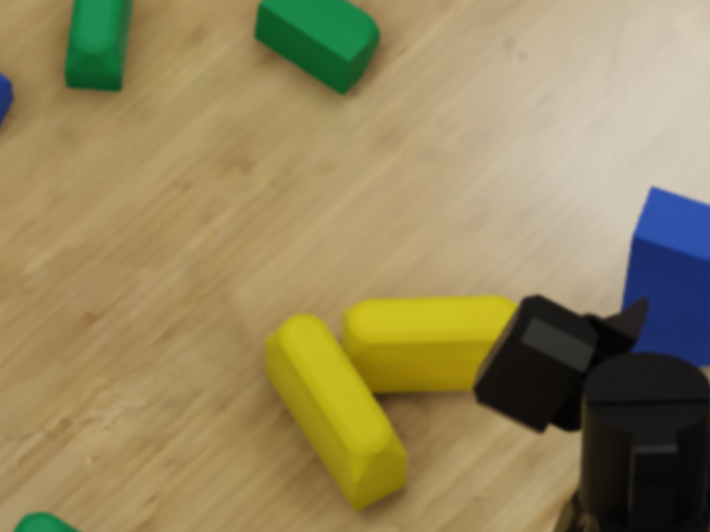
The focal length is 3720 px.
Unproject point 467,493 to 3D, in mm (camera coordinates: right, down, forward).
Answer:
(60, 121, 1993)

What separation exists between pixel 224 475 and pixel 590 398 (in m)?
0.40

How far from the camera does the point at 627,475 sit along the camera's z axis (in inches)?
64.61

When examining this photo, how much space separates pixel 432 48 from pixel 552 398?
15.87 inches

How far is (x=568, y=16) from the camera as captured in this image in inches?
83.97

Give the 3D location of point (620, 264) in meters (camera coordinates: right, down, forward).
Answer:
(0.146, -0.001, 2.058)

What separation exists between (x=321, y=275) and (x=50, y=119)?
0.599 feet

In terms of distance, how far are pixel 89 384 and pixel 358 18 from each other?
0.26 meters

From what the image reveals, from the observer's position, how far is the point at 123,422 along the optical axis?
6.595ft

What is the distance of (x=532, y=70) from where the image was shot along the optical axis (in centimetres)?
211.6

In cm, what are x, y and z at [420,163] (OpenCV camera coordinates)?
(3.7, -5.8, 208.7)

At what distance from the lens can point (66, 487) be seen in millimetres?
1992

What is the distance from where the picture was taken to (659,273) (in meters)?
1.95

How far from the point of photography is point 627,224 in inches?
81.50

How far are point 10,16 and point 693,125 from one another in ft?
1.29

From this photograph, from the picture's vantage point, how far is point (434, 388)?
79.46 inches

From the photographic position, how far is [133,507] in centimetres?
198.7

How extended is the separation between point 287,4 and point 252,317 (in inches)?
7.28
